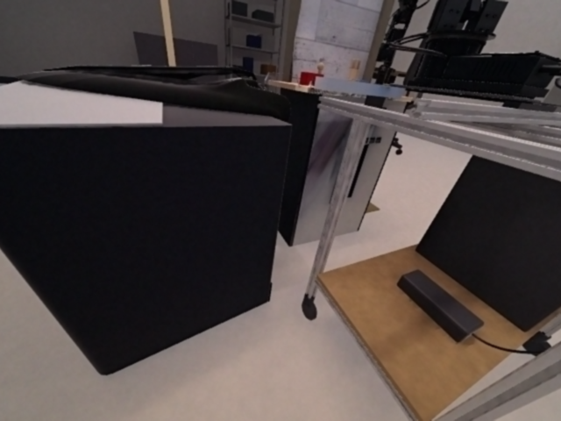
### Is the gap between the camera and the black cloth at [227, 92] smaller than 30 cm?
nope

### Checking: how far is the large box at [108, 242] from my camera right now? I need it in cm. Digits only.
29.6

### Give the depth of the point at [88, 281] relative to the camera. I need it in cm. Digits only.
30.9

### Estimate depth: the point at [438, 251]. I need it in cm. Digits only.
56.3

